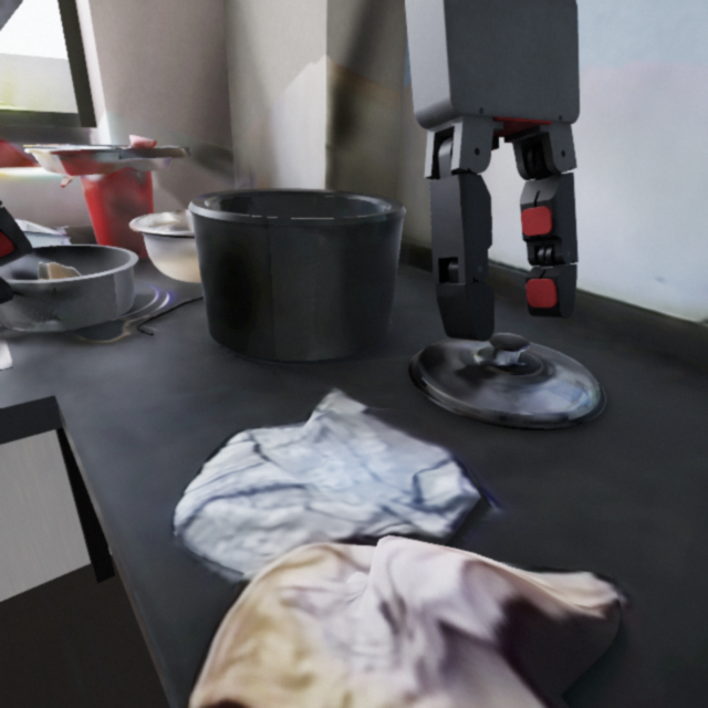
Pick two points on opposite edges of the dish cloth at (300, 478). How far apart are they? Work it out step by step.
Real size ≈ 20.4 cm
Edge pixels: (183, 494), (458, 457)
Apparent size = sqrt((458 - 183)^2 + (494 - 457)^2) = 277 px
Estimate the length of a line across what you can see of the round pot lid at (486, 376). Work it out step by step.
Real size ≈ 19.2 cm
Edge pixels: (410, 361), (606, 400)
Apparent size = sqrt((606 - 410)^2 + (400 - 361)^2) = 200 px
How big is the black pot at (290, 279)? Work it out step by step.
Real size ≈ 21.3 cm
Edge pixels: (200, 274), (397, 274)
Apparent size = 397 - 200 = 197 px
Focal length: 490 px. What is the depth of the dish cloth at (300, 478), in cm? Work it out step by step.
Depth = focal length * real size / apparent size = 490 * 20.4 / 277 = 36.1 cm
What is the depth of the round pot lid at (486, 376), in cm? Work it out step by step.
Depth = focal length * real size / apparent size = 490 * 19.2 / 200 = 47.0 cm
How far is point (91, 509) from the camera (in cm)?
108.9
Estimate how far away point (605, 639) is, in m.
0.240
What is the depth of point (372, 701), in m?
0.204
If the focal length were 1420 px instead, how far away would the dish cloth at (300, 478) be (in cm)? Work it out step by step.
Depth = focal length * real size / apparent size = 1420 * 20.4 / 277 = 104.6 cm
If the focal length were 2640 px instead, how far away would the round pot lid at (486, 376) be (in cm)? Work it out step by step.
Depth = focal length * real size / apparent size = 2640 * 19.2 / 200 = 253.4 cm
